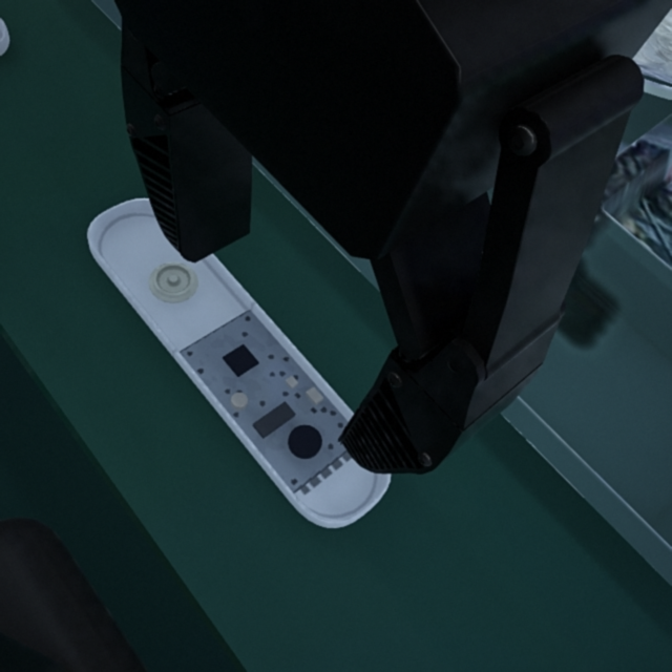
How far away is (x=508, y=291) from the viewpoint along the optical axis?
0.354 feet

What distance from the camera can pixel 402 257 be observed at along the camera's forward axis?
0.410 ft

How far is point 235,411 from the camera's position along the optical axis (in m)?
0.236

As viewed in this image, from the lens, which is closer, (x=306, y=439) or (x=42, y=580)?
(x=306, y=439)

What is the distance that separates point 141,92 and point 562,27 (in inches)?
4.75

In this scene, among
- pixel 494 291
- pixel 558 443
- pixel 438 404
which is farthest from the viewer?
pixel 558 443

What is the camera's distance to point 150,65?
0.162 metres

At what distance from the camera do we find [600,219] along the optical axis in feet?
0.925

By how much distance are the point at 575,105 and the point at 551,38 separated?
0.035ft

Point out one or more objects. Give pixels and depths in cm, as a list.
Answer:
- small white button (185, 278): 25.9 cm
- white remote case (343, 501): 22.7 cm

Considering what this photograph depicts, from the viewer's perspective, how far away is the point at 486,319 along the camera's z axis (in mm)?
116

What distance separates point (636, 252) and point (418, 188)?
21.6 centimetres

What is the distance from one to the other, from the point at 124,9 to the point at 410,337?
8.2cm

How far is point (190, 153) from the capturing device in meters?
0.183

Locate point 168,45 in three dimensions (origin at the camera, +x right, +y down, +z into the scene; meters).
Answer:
(-0.030, -0.052, 0.121)

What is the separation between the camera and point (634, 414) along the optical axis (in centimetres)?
26.4

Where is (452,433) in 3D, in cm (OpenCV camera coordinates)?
(2.4, 2.0, 13.9)

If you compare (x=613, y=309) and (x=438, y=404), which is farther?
(x=613, y=309)
